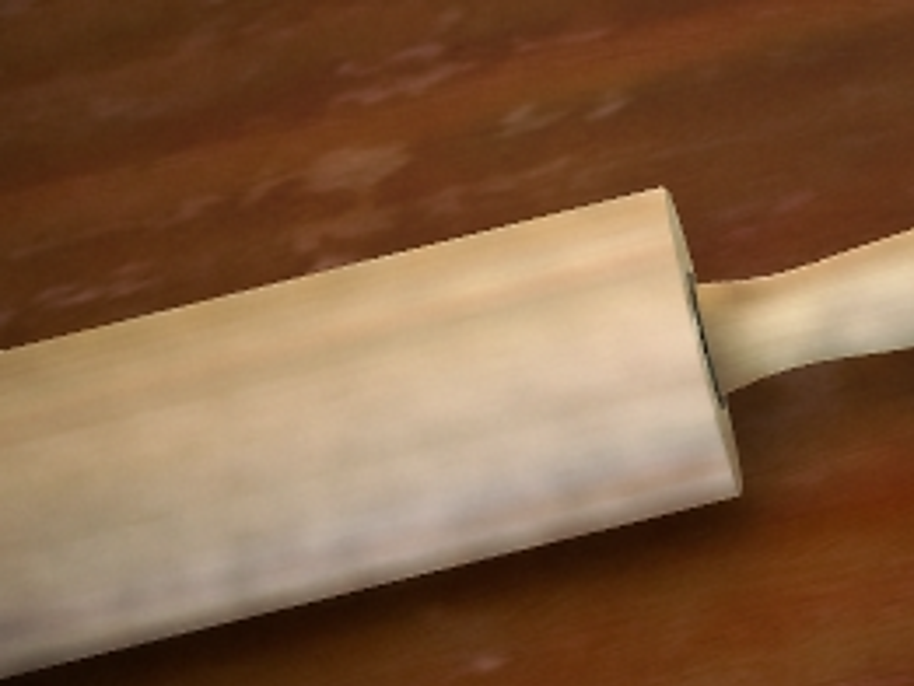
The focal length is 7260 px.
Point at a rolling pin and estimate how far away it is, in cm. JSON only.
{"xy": [590, 397], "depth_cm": 128.1}
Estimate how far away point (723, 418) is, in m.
1.306
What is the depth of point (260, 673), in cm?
131.2
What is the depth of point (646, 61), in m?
1.411
